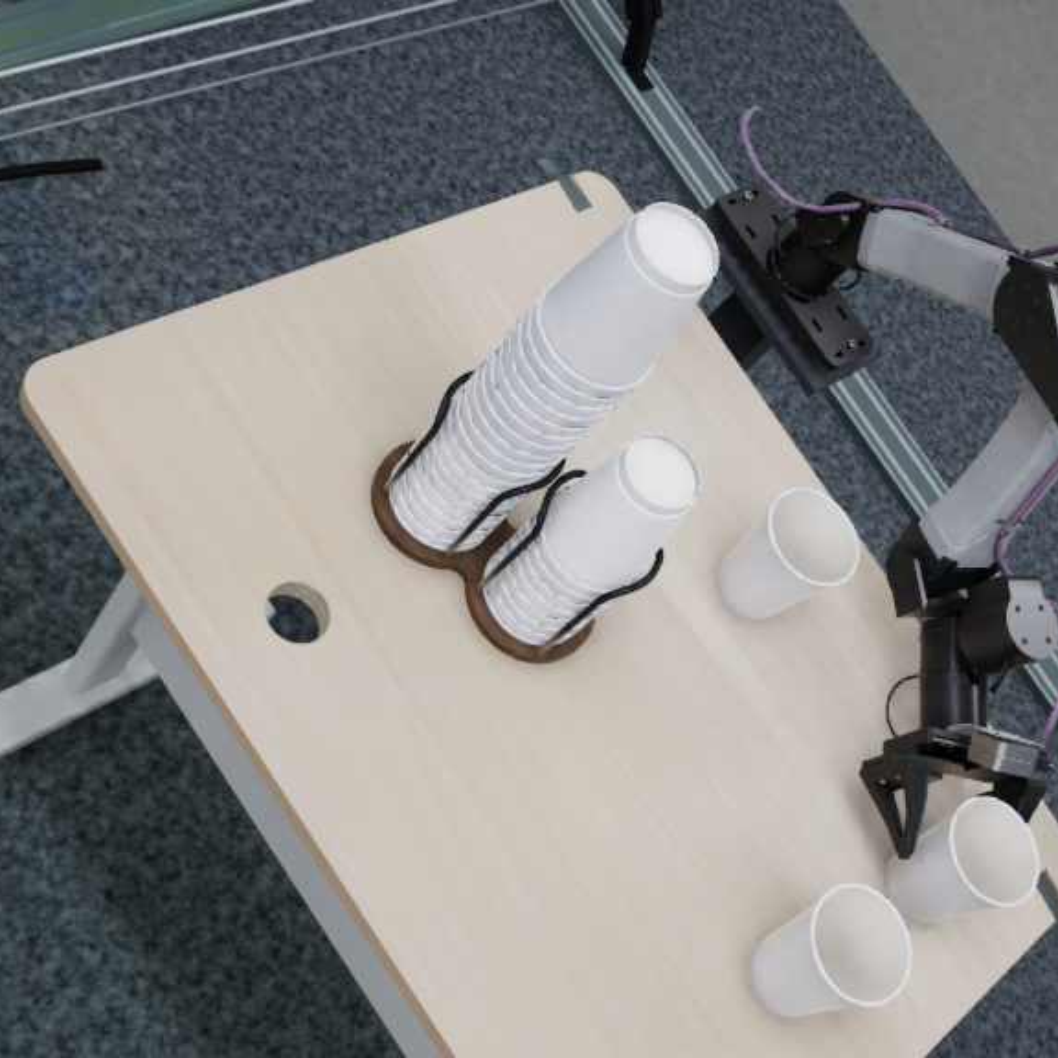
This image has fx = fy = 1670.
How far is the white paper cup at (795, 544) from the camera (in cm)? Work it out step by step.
True size ≈ 12.8 cm
Endpoints: (714, 581), (850, 520)
Apparent size = √((850 − 714)² + (581 − 520)²) = 149 px
Depth = focal length × true size ÷ apparent size = 1670 × 12.8 ÷ 149 = 143.5 cm
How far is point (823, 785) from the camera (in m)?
1.390
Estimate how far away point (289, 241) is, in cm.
224.6
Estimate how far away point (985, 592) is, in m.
1.355
